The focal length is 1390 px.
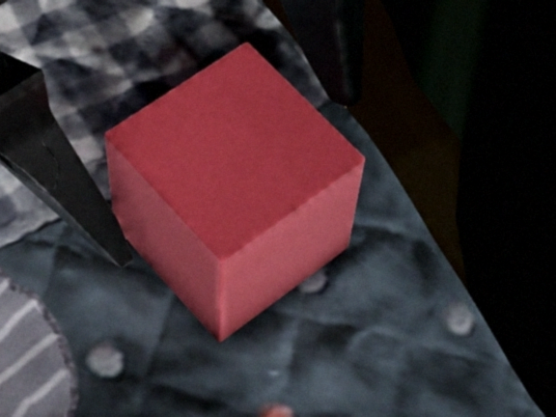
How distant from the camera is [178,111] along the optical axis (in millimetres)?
375

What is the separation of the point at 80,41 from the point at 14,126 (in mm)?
130

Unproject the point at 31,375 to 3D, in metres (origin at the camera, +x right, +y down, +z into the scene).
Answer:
(-0.068, 0.046, 0.386)

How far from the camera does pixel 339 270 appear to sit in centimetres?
40.8

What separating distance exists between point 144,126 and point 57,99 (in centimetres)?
7.0

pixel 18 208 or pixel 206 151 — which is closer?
pixel 206 151

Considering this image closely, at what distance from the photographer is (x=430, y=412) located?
0.388 meters

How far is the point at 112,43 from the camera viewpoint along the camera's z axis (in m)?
0.447

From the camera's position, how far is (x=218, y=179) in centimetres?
36.5

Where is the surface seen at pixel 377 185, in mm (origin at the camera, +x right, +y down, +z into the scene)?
(30, -7, 423)

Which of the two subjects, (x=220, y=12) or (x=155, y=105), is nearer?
(x=155, y=105)

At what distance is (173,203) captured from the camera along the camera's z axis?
1.182ft

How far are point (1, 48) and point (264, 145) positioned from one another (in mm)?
115

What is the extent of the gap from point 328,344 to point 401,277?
0.031 metres

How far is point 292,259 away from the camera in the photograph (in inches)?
15.23

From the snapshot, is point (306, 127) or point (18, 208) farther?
point (18, 208)

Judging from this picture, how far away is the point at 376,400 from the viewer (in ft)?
1.274
